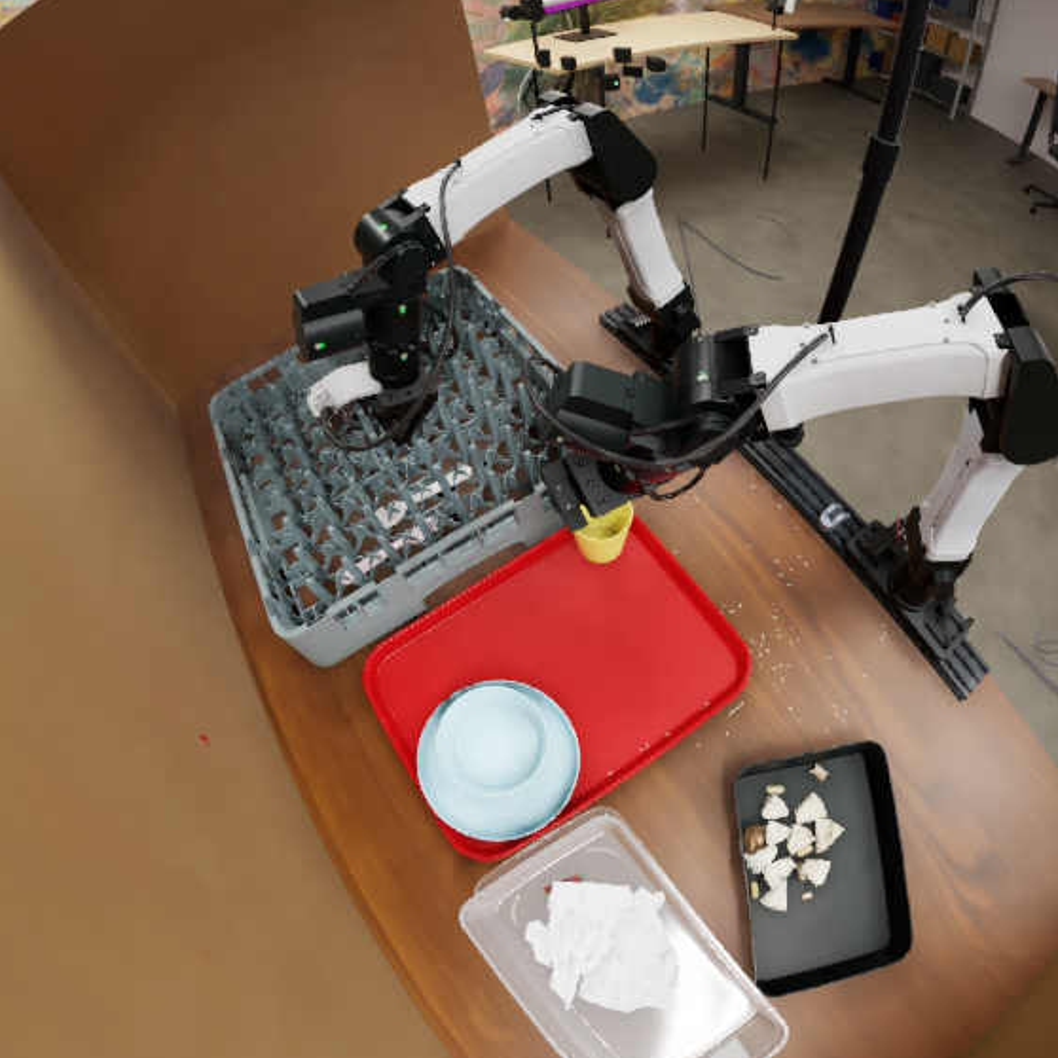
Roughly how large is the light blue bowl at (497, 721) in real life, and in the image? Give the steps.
Actual size ≈ 11.9 cm
Edge pixels: (436, 741), (547, 741)
Size in pixels = 547 - 436 = 111 px
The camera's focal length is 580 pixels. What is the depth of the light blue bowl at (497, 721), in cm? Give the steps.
Depth = focal length · actual size / size in pixels = 580 · 11.9 / 111 = 62.2 cm
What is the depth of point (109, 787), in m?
0.326
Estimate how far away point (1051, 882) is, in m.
0.458
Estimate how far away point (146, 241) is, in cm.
73.5
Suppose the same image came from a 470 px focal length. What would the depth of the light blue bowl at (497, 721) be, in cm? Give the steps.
Depth = focal length · actual size / size in pixels = 470 · 11.9 / 111 = 50.4 cm
